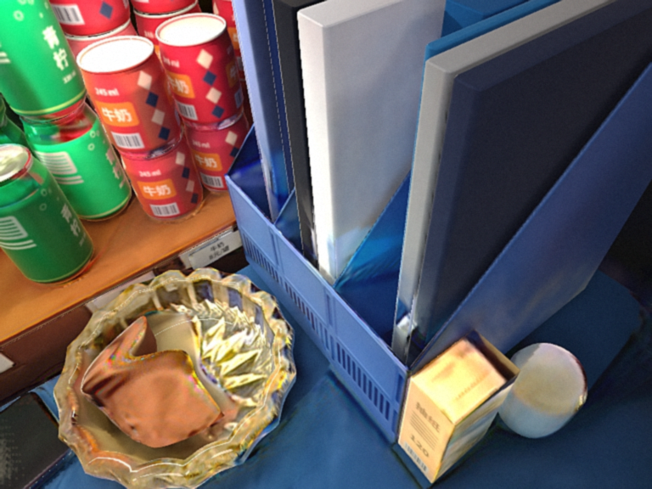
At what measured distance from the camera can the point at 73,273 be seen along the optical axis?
0.439 metres

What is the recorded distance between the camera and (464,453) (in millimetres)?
368

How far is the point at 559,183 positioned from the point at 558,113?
0.048 meters

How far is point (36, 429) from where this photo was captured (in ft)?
1.288

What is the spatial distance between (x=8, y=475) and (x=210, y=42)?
1.261 feet

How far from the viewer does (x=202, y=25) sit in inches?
16.67

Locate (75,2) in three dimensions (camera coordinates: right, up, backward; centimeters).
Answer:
(-20.6, 19.9, -38.8)

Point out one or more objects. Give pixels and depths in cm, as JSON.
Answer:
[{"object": "white canister", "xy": [550, 373], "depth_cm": 33.9}, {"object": "brown cloth", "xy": [136, 396], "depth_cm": 38.2}, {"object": "green can", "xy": [46, 218], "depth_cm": 39.3}, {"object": "milk can", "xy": [140, 99], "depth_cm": 39.0}, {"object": "yellow carton", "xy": [453, 403], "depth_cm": 28.1}]

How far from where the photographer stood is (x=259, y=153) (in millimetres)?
432

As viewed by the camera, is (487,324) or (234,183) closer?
(487,324)

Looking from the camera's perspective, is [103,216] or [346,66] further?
[103,216]

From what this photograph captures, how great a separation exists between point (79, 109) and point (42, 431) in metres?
0.278

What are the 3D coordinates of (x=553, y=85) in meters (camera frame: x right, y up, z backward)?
(0.095, 0.067, -0.197)

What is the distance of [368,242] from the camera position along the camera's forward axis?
32.5 cm

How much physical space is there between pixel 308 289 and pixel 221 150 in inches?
7.31

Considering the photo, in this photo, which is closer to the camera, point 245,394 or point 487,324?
point 487,324

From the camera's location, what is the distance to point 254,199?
0.463 metres

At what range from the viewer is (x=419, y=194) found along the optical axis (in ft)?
0.753
